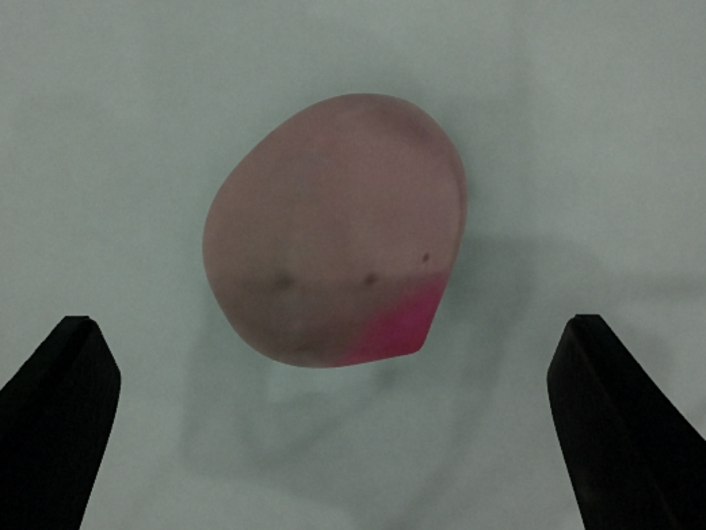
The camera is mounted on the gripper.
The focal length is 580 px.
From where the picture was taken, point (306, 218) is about 107 mm away.
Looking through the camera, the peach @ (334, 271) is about 109 mm away.
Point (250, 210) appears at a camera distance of 111 mm.
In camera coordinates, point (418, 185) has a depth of 111 mm.
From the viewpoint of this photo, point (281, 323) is 117 mm away.
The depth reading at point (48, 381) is 96 mm.
